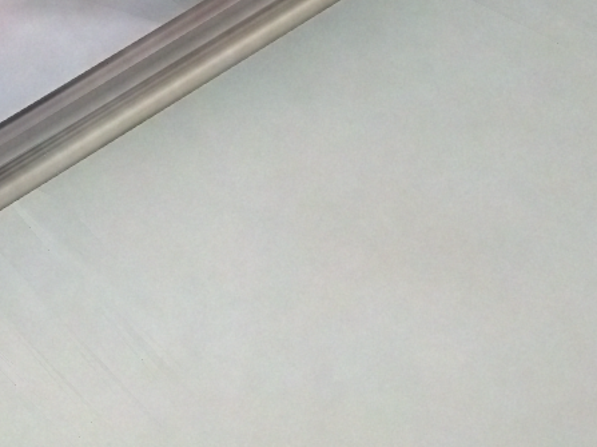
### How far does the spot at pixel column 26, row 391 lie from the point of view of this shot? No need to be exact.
1.4 m.

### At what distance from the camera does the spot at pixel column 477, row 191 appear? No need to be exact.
1.5 m.

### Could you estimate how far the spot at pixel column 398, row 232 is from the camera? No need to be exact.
1.4 m.

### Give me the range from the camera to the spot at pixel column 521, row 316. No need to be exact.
1.4 m.

